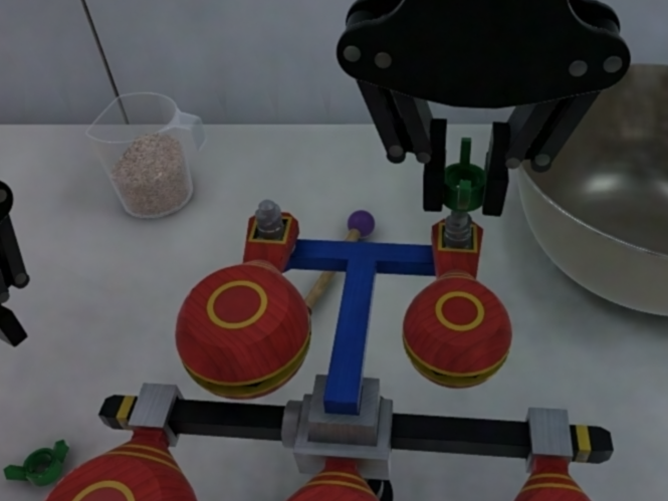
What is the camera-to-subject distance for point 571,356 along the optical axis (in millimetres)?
400

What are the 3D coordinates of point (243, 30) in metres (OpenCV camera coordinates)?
(-0.079, -0.194, 0.553)

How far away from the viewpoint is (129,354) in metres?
0.428

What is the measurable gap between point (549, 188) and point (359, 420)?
0.333 meters

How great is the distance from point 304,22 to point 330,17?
24 mm

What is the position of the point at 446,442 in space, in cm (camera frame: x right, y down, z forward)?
(4.2, 7.1, 23.2)

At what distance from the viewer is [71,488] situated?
22.0cm

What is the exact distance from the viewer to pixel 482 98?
0.200 m

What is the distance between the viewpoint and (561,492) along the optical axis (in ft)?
0.682

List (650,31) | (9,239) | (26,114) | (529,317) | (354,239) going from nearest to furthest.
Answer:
(9,239)
(529,317)
(354,239)
(650,31)
(26,114)

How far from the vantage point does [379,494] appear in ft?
0.885

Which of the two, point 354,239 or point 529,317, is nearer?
point 529,317

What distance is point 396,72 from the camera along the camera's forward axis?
0.199 metres

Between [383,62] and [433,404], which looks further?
[433,404]

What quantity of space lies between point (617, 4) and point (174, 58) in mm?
389

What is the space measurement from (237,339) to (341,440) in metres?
0.054

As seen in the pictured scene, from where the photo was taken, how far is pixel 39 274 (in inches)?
19.22
